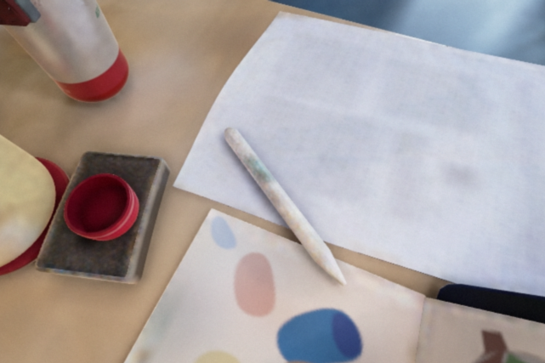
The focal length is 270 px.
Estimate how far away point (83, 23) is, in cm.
18.8
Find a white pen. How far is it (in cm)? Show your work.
Location: (315, 246)
Opposite edges: (226, 128), (344, 284)
Apparent span = sqrt((344 - 226)^2 + (284 - 128)^2) = 196 px
Real span: about 13.8 cm
Distance = focal length * real span / apparent span = 270 * 13.8 / 196 = 19.0 cm
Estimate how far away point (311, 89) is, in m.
0.244
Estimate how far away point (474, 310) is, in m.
0.147
